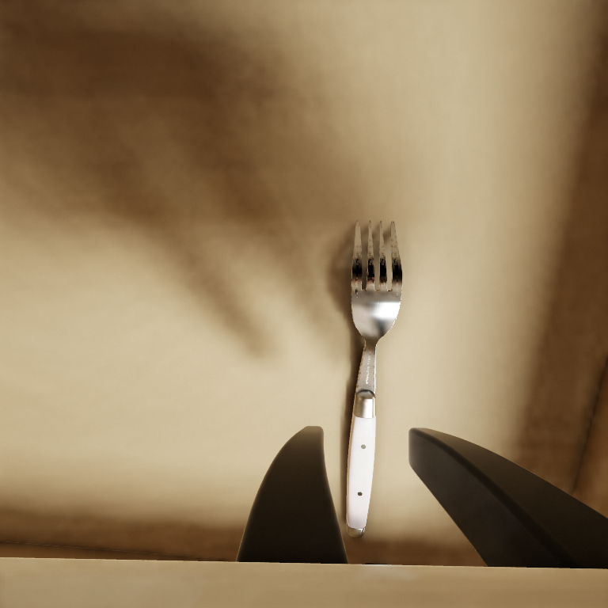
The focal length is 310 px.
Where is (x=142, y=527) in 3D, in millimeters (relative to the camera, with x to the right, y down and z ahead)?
(-113, 156, 217)

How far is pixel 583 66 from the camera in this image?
0.492 ft

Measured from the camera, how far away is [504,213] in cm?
16.5

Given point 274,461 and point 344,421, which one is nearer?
point 274,461

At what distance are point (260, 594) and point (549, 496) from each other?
0.073 meters

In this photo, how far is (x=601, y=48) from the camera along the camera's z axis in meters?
0.148

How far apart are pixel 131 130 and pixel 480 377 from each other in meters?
0.239

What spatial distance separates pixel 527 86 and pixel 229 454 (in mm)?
263

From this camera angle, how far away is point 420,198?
16.5 centimetres

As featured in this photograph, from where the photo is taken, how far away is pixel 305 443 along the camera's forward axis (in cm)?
10.4

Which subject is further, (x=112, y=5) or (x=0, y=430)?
(x=0, y=430)

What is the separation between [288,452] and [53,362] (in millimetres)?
181

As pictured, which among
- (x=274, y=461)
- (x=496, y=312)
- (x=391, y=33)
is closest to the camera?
(x=274, y=461)

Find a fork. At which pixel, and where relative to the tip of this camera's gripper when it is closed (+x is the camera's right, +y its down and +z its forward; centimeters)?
[373,309], offset (0.7, -5.7, 1.7)

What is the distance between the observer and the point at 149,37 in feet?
0.512

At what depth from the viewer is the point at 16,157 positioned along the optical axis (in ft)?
0.560

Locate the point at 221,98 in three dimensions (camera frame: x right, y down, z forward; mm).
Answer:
(-43, -106, 160)

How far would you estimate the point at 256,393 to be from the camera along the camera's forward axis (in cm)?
19.2
